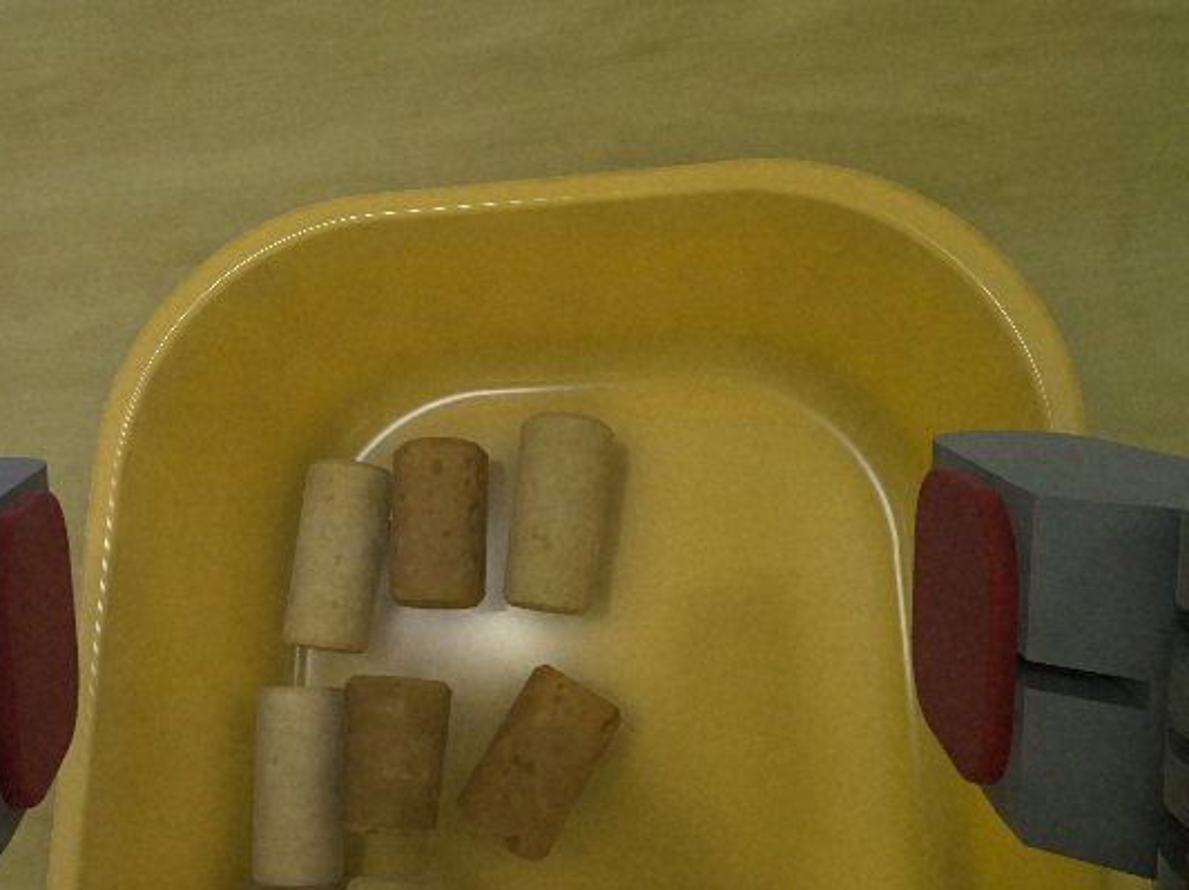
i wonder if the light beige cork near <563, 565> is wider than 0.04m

no

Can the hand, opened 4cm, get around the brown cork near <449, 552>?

yes

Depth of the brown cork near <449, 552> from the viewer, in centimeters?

Roughly 22.9cm.

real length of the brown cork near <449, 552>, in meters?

I'd guess 0.036m.

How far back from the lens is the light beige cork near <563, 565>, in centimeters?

About 22.5cm from the camera.

